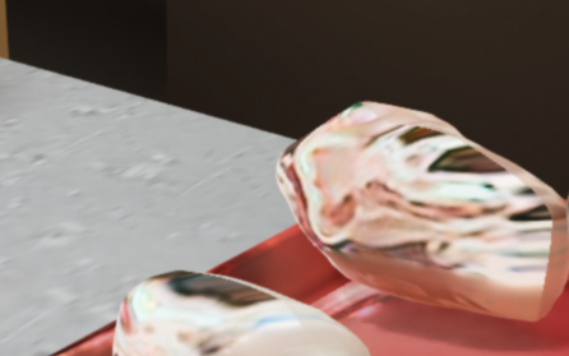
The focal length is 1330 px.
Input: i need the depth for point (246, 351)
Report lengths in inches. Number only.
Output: 20.7
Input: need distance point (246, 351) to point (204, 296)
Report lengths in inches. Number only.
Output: 1.2
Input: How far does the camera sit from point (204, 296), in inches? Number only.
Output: 21.4
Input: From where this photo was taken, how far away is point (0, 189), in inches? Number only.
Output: 32.1
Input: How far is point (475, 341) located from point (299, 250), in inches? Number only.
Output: 3.9
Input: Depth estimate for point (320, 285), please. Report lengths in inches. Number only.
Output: 27.3
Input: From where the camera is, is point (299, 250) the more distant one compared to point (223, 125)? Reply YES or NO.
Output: NO
